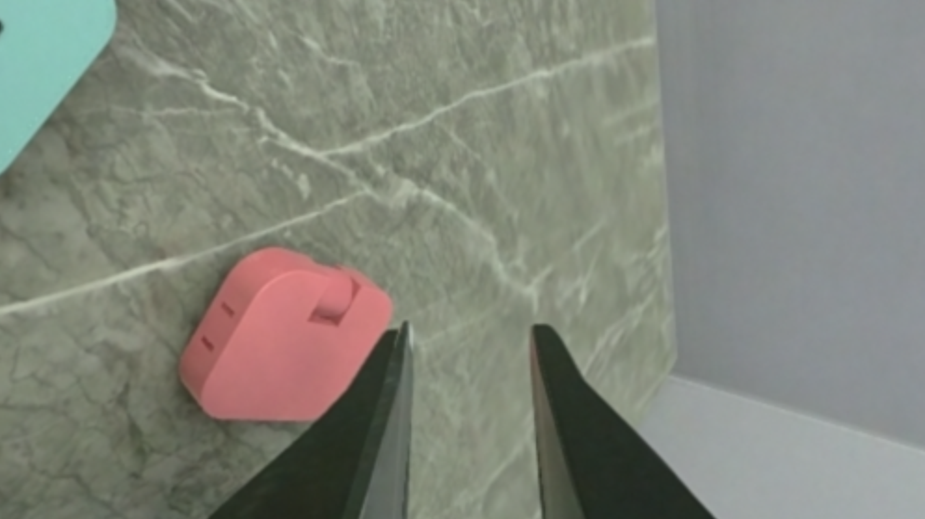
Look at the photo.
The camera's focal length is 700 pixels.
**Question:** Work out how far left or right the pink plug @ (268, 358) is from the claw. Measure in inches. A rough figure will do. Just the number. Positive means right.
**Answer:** -3

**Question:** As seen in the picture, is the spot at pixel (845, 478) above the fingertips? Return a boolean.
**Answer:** false

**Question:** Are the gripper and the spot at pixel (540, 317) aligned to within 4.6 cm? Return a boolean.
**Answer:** false

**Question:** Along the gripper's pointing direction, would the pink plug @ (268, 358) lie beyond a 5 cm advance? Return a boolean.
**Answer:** true

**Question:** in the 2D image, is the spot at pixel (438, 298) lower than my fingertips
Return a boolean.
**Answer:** false

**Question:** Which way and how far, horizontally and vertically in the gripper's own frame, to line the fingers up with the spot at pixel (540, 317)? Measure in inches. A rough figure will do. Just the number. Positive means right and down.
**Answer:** [2, 4]

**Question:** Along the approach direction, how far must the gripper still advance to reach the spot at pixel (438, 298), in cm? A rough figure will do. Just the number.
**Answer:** 18

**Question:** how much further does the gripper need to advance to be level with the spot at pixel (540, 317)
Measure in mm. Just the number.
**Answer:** 255

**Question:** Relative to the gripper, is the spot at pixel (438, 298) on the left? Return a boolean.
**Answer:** true

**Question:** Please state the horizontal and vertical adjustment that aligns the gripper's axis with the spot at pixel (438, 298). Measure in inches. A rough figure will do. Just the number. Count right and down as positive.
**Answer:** [-1, 2]

